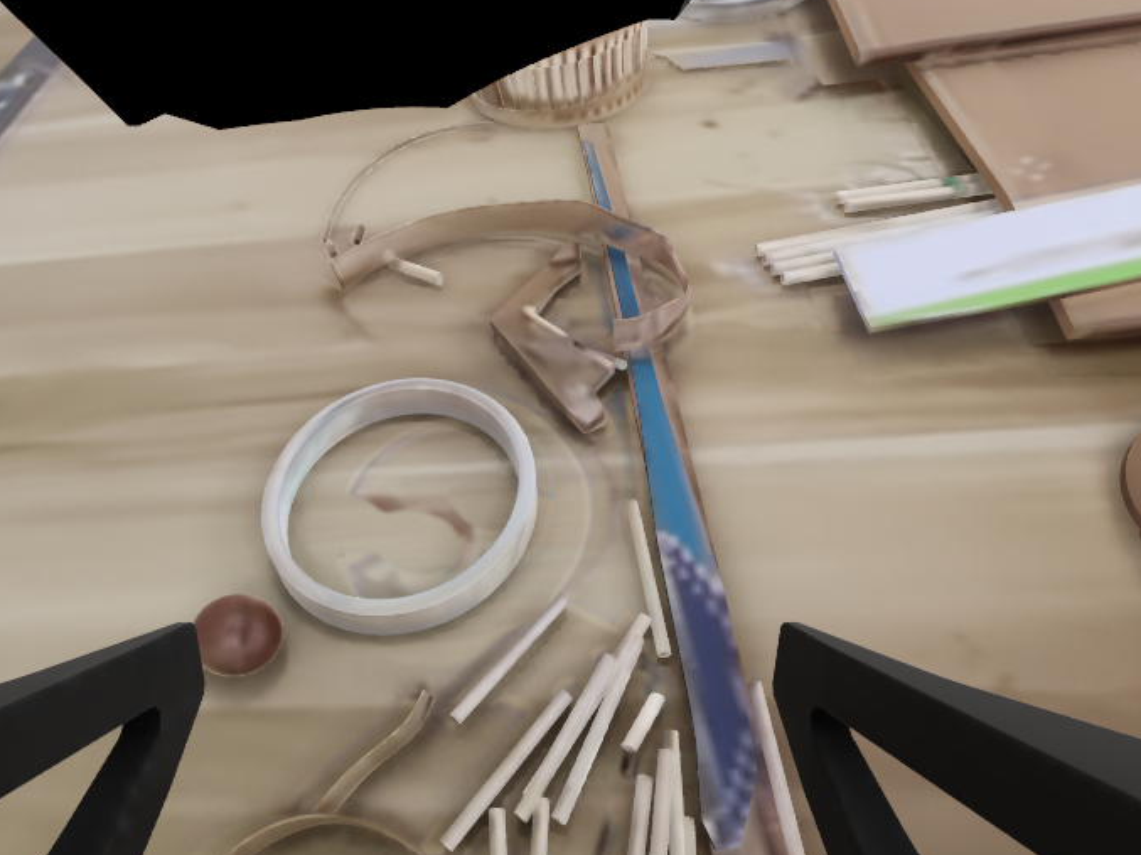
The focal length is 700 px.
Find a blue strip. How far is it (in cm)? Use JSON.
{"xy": [727, 785], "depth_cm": 17.0}
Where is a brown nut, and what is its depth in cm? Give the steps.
Pixel: (231, 638)
Edges: (232, 593), (247, 674)
Size in the image = sqrt((247 - 232)^2 + (674 - 593)^2) = 82 px
Physical size: about 2.3 cm
Distance = focal length * physical size / size in the image = 700 * 2.3 / 82 = 19.6 cm
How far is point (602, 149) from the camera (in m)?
0.349
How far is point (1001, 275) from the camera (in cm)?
24.2
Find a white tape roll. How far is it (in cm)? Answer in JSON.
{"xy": [439, 393], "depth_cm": 25.4}
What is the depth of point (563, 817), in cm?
17.2
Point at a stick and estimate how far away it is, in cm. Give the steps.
Pixel: (489, 793)
Edges: (445, 846), (567, 693)
Size in the image = sqrt((567 - 445)^2 + (846 - 693)^2) = 196 px
Physical size: about 4.7 cm
Distance = focal length * physical size / size in the image = 700 * 4.7 / 196 = 16.8 cm
